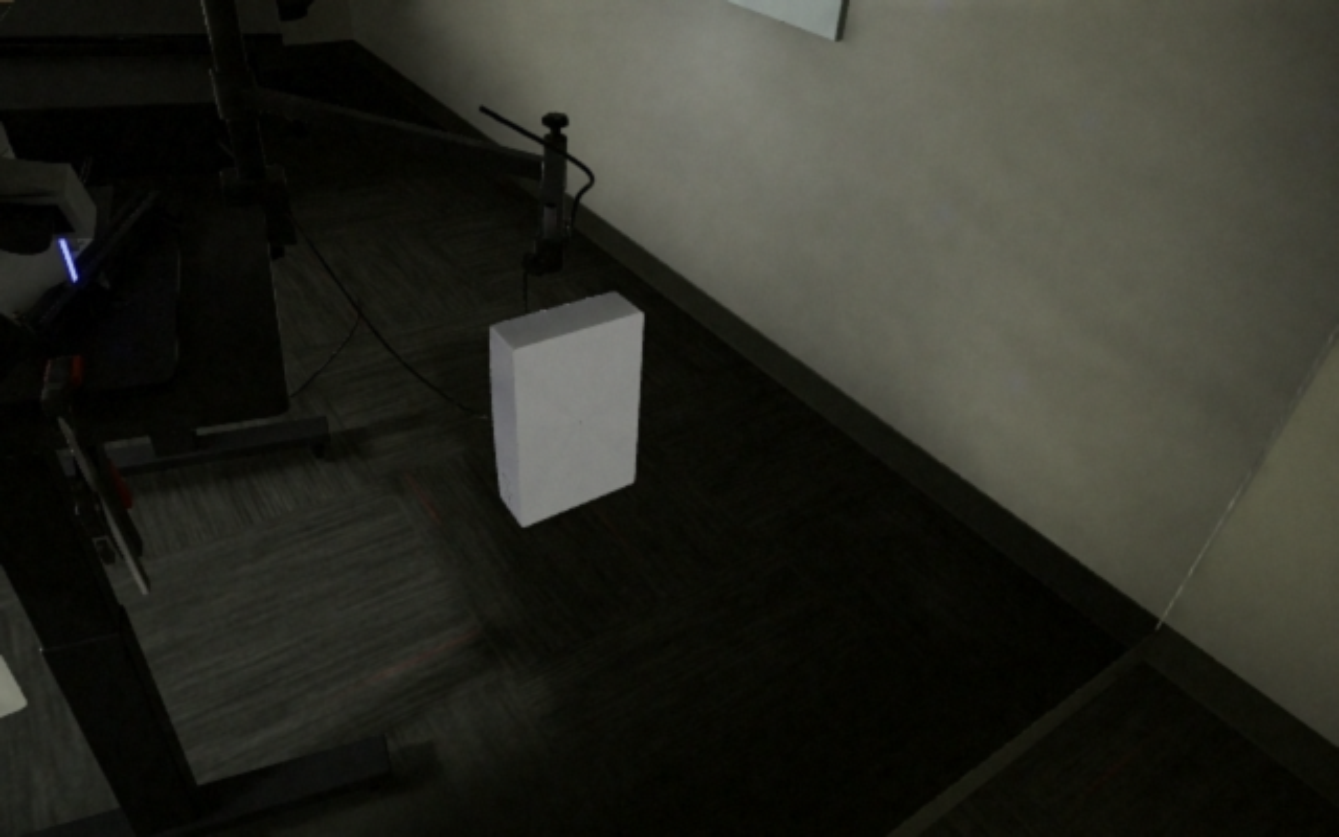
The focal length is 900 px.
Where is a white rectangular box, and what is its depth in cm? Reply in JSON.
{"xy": [547, 363], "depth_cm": 43.9}
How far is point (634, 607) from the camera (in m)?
1.760
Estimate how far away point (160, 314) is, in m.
0.834
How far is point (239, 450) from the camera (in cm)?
190.8
